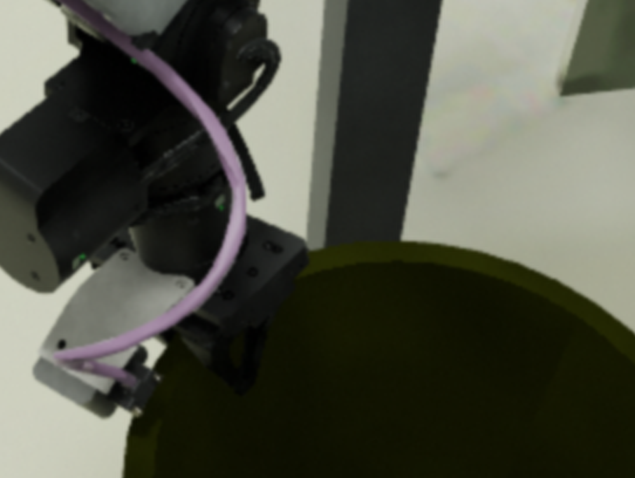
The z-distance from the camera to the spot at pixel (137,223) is 632 millimetres.
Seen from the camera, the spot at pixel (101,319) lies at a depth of 662 millimetres.
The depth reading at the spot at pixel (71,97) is 582 millimetres.
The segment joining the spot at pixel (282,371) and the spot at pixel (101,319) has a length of 162 millimetres.
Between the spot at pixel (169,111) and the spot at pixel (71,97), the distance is 43 millimetres.
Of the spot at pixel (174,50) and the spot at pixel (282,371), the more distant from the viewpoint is the spot at pixel (282,371).
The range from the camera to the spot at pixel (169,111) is 586 millimetres.
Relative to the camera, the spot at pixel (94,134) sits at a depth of 569 millimetres.
